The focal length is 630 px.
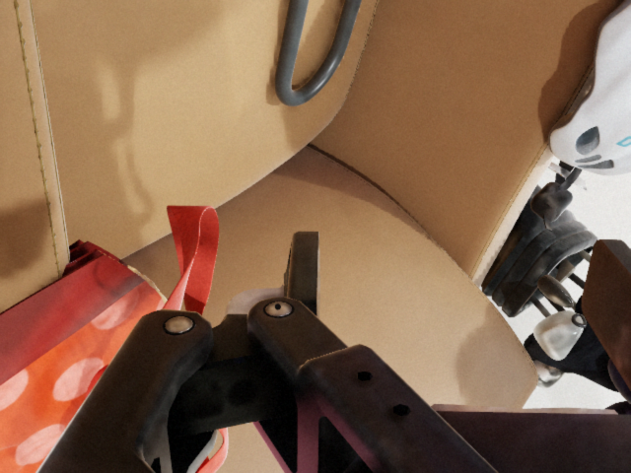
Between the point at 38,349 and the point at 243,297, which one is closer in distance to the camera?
the point at 243,297

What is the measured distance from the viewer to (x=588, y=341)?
0.777 m

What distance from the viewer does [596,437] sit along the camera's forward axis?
0.302 feet

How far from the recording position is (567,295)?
824 millimetres

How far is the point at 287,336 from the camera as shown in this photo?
0.362 ft

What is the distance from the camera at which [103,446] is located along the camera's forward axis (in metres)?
0.086

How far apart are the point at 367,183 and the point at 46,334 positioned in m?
0.690

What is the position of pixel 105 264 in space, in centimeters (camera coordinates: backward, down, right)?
(-20.4, 0.9, -6.8)

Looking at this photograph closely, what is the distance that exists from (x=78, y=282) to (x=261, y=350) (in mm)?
107

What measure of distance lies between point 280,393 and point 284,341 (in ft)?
0.056

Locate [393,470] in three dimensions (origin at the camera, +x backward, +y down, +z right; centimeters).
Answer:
(-7.8, 2.9, 1.0)

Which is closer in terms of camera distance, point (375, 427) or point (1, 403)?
point (375, 427)

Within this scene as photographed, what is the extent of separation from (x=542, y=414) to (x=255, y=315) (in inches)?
2.04

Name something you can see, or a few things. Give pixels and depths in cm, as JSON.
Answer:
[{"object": "black lock", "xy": [284, 97], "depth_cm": 64.0}]

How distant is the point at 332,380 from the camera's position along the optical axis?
0.093 metres

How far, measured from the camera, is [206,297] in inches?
11.92

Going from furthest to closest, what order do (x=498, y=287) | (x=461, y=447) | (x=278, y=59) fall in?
(x=498, y=287) > (x=278, y=59) > (x=461, y=447)

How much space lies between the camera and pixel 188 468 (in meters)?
0.113
